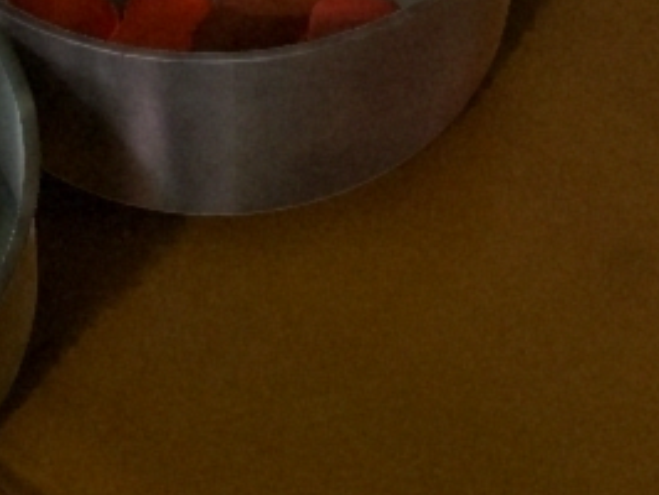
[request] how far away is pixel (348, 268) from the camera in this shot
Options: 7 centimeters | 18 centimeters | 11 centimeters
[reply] 18 centimeters
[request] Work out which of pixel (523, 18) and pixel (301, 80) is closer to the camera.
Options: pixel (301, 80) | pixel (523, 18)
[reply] pixel (301, 80)
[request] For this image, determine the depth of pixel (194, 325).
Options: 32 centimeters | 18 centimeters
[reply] 18 centimeters
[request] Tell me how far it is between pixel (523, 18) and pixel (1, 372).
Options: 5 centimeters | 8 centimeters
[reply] 8 centimeters
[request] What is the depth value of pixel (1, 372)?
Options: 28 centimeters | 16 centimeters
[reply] 16 centimeters
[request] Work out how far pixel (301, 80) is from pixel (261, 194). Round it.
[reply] 2 centimeters
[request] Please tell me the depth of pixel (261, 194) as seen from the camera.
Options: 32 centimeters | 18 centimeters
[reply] 18 centimeters
